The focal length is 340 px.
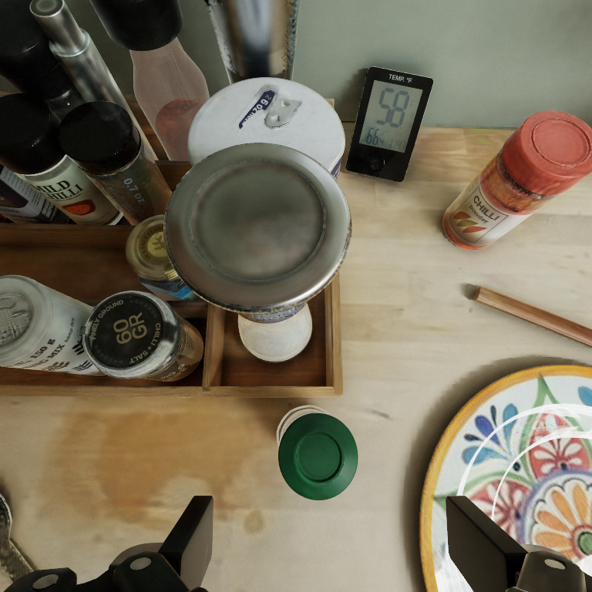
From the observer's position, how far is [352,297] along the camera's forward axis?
31.6cm

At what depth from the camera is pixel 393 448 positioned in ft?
0.922

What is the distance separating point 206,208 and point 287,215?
0.092 feet

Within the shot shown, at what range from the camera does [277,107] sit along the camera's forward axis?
19.0 centimetres

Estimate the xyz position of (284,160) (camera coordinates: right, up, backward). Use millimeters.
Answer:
(-4, 48, -122)

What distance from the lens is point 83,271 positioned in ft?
1.010

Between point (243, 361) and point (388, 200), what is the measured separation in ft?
0.697

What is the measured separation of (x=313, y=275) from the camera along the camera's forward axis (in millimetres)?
111

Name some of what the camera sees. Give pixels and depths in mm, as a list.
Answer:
- digital thermometer [406, 95]: 307 mm
- jar [495, 210]: 271 mm

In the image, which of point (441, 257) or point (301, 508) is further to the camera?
point (441, 257)

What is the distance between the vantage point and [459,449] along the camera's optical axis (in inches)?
10.49

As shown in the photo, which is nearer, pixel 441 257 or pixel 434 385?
pixel 434 385

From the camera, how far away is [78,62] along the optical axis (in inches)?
8.50

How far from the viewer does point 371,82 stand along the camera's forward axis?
12.09 inches

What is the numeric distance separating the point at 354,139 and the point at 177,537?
0.329 m

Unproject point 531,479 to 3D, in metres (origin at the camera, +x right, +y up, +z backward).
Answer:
(0.187, -0.146, -0.272)

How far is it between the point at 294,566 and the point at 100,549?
146mm

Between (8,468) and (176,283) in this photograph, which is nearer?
(176,283)
